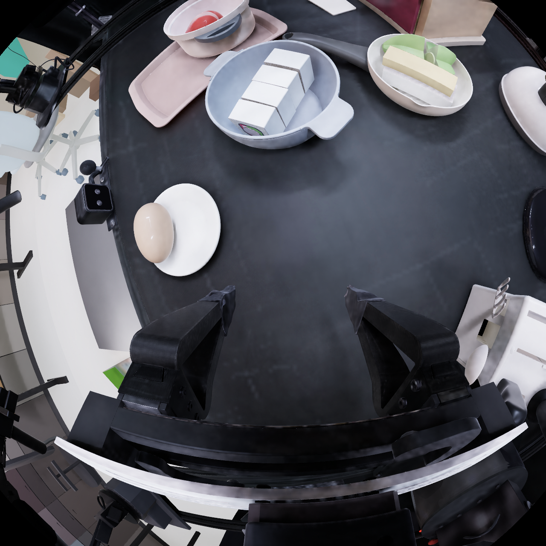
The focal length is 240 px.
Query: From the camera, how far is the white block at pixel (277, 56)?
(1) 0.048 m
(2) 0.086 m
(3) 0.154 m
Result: 3
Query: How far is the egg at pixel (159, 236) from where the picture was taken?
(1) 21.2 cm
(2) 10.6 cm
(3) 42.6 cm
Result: 1
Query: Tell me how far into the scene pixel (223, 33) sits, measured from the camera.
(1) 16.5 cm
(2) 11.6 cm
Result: 1
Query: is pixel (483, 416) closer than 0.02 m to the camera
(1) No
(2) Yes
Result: 1
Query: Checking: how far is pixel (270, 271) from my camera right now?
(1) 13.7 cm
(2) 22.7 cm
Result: 2
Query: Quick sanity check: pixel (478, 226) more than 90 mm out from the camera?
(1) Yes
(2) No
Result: 1
